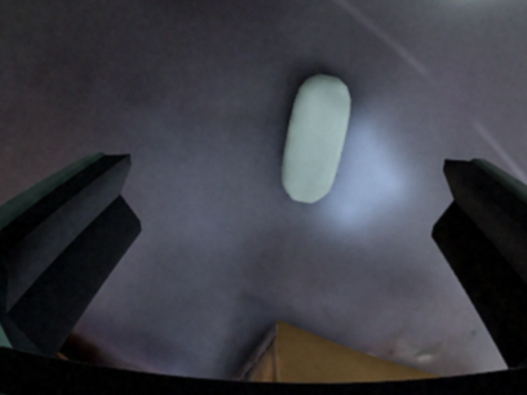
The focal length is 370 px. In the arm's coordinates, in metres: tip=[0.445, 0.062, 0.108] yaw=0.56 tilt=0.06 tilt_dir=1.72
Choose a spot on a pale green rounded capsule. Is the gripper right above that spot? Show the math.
Pale green rounded capsule: at (318, 151)
Going straight down, the gripper lands at: (287, 136)
Offset right in the picture ≈ 0.013 m
Offset up in the picture ≈ -0.006 m
Picture right, in the arm's axes = (cos(yaw), sin(yaw)) = (cos(0.56), sin(0.56)) = (0.847, 0.531)
Picture up, in the arm's axes = (-sin(yaw), cos(yaw)) = (-0.531, 0.847)
Move = offset right · picture right + offset up · picture up = 0.013 · (0.847, 0.531) + (-0.006) · (-0.531, 0.847) = (0.014, 0.002) m
Target = tip + move = (0.445, 0.062) + (0.014, 0.002) = (0.459, 0.064) m
Distance to move = √(0.014² + 0.002²) = 0.014 m
Lined up (within 0.02 m)? 0.014 < 0.02, so yes
